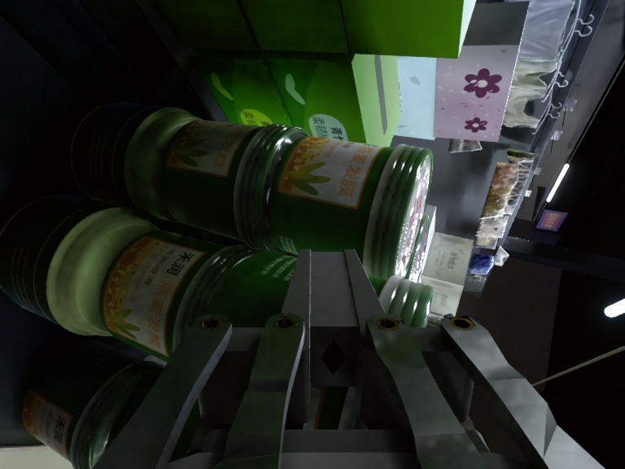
Looking through the camera, the pink flowered tissue box located at (472, 86) is about 56.5 centimetres away.
Seen from the camera, the dark jar located at (119, 148) lies at a depth of 28.9 centimetres.
In camera coordinates, pixel (88, 401) has a depth of 30.2 centimetres.
When pixel (119, 105) and pixel (249, 284) are compared by distance to the camera, the closer is pixel (249, 284).
Between pixel (321, 174) and pixel (375, 422), the one that lies farther from the camera is pixel (321, 174).
The camera is separated from pixel (557, 1) by 151.4 centimetres.
